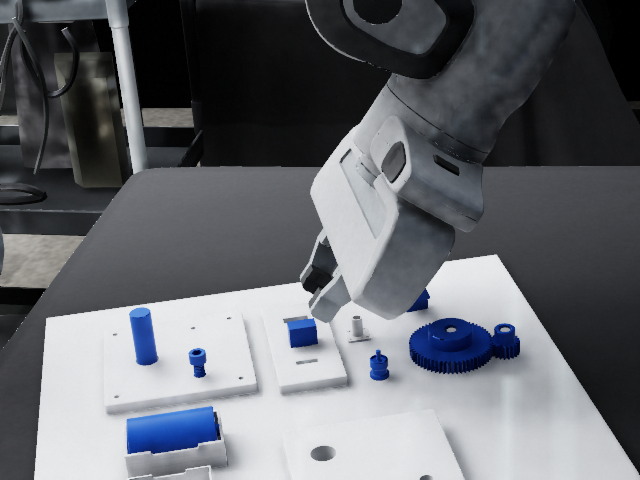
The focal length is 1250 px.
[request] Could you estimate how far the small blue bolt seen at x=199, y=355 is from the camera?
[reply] The camera is 90.5 centimeters from the small blue bolt seen at x=199, y=355.
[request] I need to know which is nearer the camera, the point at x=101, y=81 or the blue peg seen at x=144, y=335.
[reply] That's the blue peg seen at x=144, y=335.
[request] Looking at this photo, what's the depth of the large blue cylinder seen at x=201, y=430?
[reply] 82.1 centimeters from the camera.
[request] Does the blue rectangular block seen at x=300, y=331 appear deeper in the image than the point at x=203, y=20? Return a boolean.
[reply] False
